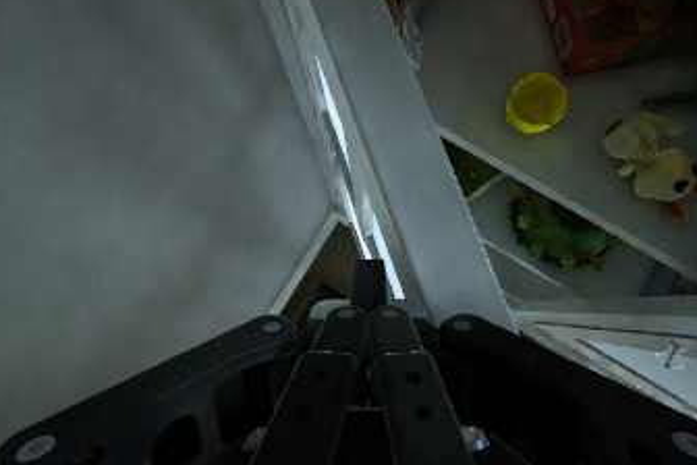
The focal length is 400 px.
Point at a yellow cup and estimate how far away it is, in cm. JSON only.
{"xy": [523, 108], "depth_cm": 43.2}
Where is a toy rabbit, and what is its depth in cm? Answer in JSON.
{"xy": [639, 156], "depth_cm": 38.5}
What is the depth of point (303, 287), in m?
1.087
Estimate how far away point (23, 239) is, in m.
0.259
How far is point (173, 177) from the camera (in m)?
0.365
